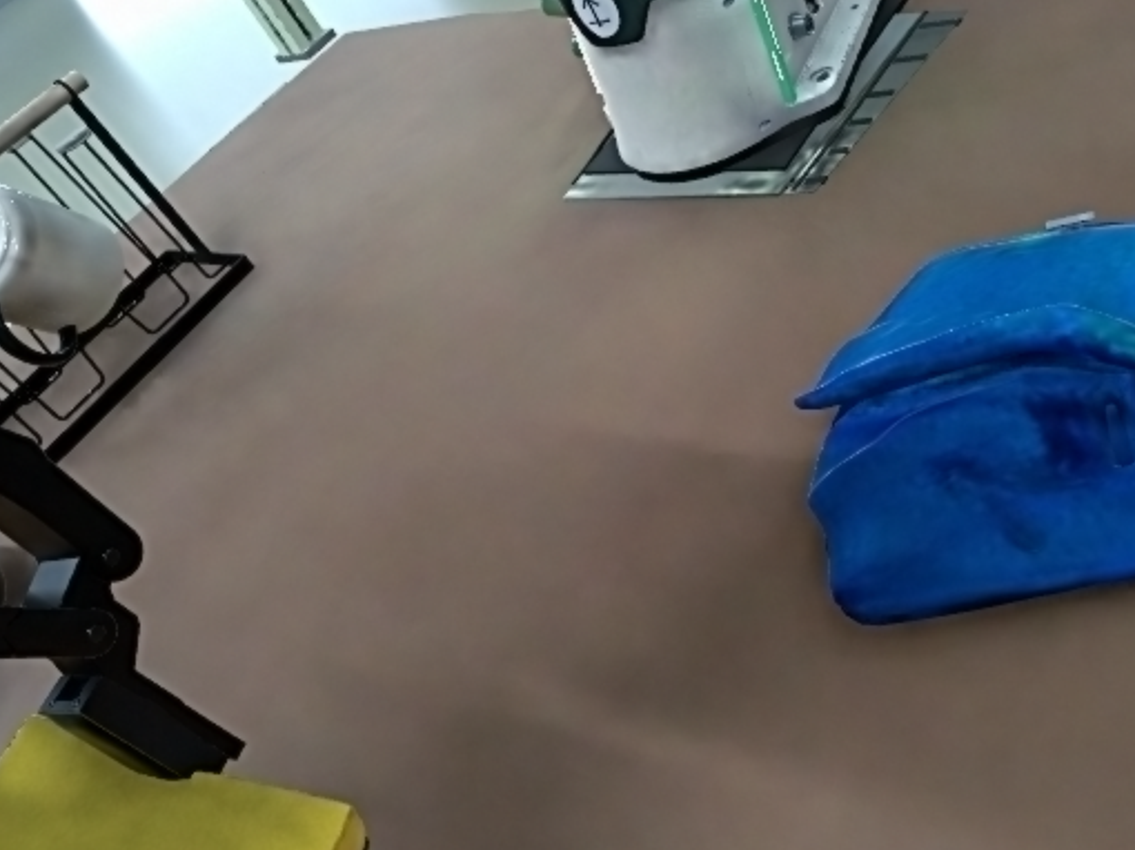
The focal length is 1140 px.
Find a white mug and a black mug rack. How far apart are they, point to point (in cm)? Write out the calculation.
White mug: pixel (50, 268), depth ≈ 75.7 cm
Black mug rack: pixel (21, 127), depth ≈ 81.4 cm
Gap across the image ≈ 11.8 cm
Depth gap = 81.4 − 75.7 = 5.7 cm
Distance = √(gap across the image² + depth gap²) = √(11.8² + 5.7²) = 13.1 cm
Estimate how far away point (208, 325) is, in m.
0.867
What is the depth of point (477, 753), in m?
0.465
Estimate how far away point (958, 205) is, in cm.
59.2
